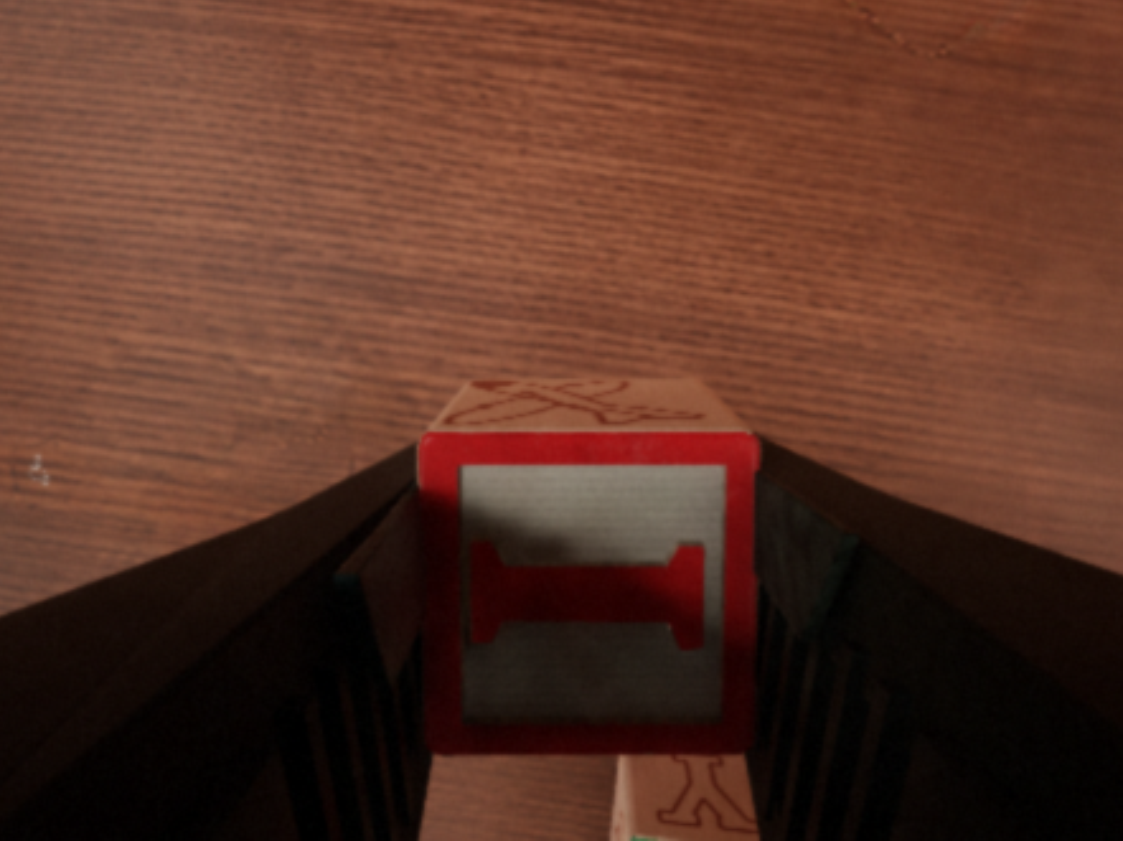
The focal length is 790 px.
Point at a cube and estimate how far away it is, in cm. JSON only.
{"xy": [595, 649], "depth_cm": 7.0}
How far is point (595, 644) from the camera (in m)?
0.07
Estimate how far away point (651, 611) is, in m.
0.07
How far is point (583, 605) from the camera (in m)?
0.07
